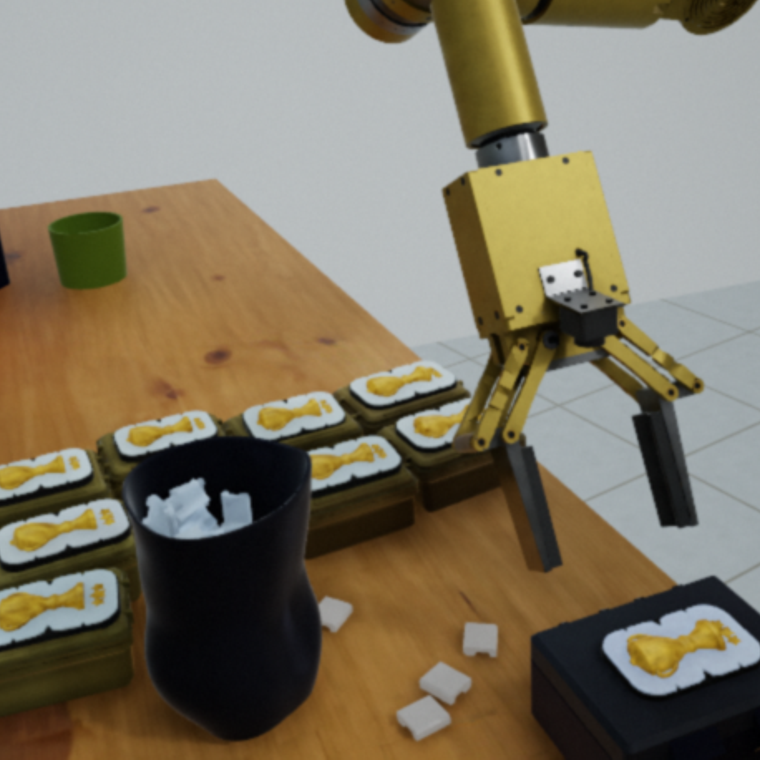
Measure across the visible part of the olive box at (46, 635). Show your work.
True span ≈ 7.1 cm
Edge pixels: (34, 582), (63, 701)
Span in pixels = √((63 - 34)² + (701 - 582)²) = 122 px
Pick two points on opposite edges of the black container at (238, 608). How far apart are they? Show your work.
True span ≈ 16.3 cm
Edge pixels: (214, 436), (233, 741)
Span in pixels = √((233 - 214)² + (741 - 436)²) = 306 px
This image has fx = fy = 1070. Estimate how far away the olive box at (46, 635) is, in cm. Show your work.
Distance = focal length × true span / span in pixels = 1070 × 7.1 / 122 = 62.3 cm
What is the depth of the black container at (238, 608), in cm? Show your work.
Distance = focal length × true span / span in pixels = 1070 × 16.3 / 306 = 57.0 cm
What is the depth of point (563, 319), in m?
0.589
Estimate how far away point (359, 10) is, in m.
0.704
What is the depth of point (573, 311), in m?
0.575
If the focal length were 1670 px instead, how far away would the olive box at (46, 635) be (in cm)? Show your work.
Distance = focal length × true span / span in pixels = 1670 × 7.1 / 122 = 97.2 cm
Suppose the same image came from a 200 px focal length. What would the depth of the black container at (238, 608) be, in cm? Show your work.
Distance = focal length × true span / span in pixels = 200 × 16.3 / 306 = 10.7 cm
